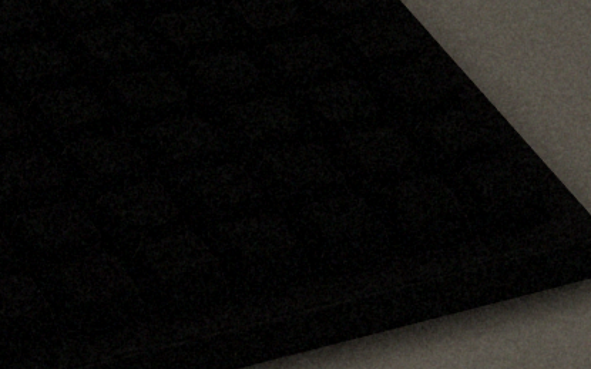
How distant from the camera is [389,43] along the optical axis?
0.772 meters

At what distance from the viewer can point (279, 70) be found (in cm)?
76.2

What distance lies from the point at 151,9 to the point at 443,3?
8.1cm

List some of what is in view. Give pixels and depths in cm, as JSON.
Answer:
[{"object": "black keyboard", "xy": [174, 160], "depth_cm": 73.1}]

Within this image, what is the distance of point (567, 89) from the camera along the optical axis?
0.797 m

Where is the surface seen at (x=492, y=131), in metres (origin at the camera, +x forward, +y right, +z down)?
(0.746, 0.043, -0.011)

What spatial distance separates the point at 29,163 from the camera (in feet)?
2.381

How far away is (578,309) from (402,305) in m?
0.041

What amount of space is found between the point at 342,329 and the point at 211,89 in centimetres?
7.1

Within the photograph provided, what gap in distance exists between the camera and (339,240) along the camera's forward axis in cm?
71.2

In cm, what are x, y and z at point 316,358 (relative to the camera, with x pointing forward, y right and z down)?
(71.1, 0.4, 3.6)

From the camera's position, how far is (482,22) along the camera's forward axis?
817mm

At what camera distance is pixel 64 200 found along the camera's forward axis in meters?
0.722

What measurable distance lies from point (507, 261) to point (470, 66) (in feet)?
0.294

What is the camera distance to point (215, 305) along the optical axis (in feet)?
2.308
